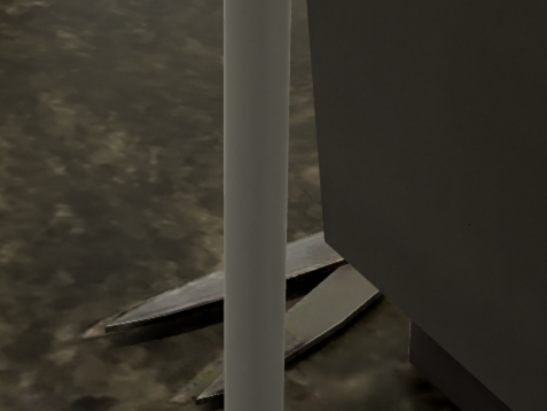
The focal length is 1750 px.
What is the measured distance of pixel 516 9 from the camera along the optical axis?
27.7 cm

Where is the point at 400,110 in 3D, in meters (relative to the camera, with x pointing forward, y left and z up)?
(0.324, -0.024, 0.017)

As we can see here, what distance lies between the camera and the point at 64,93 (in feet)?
1.733

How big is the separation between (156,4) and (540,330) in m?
0.307

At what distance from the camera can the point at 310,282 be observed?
1.433 feet

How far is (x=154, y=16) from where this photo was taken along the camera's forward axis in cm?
57.6

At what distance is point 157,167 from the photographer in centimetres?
48.9

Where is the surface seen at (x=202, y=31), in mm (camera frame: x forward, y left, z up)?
(566, 23, 56)

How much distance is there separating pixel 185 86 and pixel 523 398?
0.237m

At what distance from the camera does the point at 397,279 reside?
13.70 inches

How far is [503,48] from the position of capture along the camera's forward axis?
285 millimetres

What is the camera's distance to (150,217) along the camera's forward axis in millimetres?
465

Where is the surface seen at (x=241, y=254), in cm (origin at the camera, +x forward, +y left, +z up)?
(8.9, 0.2, -0.2)

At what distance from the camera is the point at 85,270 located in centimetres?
44.3

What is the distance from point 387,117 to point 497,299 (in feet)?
0.135
